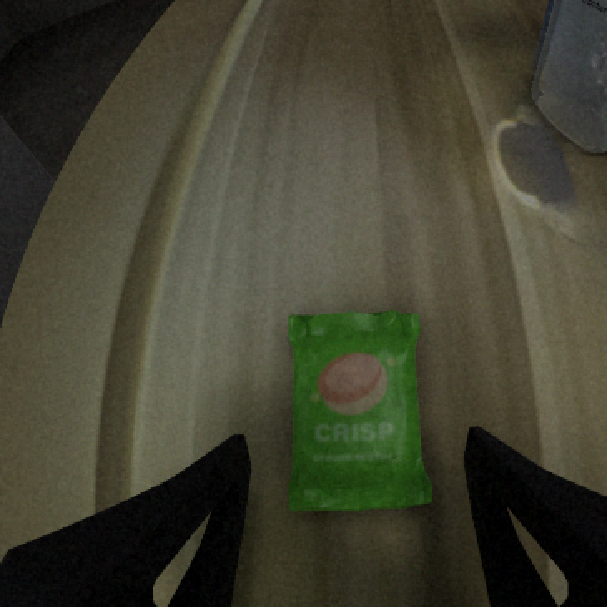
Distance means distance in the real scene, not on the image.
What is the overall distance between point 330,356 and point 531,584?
0.10 m

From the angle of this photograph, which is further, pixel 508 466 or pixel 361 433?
pixel 361 433

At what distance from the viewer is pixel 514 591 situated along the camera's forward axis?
0.222 ft

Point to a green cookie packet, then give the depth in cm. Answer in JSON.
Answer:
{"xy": [348, 389], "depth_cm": 13.6}

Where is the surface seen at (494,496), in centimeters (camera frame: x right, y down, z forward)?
(4.7, 5.2, 8.7)

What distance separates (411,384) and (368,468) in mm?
33

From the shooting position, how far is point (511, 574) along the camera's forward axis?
7.1cm

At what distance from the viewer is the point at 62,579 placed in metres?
0.04

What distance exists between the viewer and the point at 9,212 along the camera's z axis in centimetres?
29.7

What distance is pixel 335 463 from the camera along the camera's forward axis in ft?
0.42

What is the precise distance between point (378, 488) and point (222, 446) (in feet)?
0.20

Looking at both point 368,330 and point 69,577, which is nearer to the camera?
point 69,577

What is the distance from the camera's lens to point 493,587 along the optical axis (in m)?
0.07

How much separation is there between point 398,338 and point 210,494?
0.09 metres

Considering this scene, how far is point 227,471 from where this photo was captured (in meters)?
0.09

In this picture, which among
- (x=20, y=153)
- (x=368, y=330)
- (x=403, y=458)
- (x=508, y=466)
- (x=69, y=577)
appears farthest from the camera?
(x=20, y=153)

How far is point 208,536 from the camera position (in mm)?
92

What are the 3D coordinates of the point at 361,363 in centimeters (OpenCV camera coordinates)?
(2.0, 2.1, 13.9)
